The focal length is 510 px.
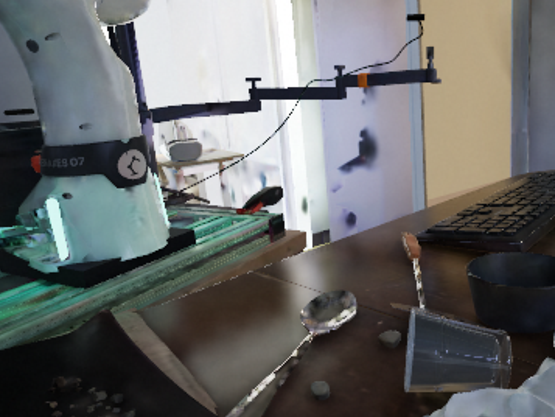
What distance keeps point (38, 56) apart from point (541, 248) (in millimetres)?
591

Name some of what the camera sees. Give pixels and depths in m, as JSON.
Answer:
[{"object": "slotted spatula", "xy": [409, 238], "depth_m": 0.598}, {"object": "small clear cup", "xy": [437, 339], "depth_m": 0.301}]

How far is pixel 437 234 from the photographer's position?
61.1cm

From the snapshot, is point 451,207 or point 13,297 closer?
point 13,297

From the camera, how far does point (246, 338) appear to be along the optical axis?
427 millimetres

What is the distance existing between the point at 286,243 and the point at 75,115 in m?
0.373

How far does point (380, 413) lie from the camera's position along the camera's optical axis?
30.8 cm

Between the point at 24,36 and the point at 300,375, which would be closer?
the point at 300,375

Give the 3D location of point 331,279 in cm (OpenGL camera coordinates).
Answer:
(5.8, -7.5, -53.4)

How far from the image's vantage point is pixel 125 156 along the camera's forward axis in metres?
0.623

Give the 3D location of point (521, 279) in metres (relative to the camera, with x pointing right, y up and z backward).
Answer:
(0.216, -0.063, -0.431)

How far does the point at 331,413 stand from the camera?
31.5 centimetres

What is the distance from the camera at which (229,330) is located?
1.462ft

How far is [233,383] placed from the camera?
1.191ft

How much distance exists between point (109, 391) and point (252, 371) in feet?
0.313

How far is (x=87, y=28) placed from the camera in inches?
22.59

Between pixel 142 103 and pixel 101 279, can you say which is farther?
pixel 142 103

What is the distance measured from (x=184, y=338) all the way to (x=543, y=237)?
429 millimetres
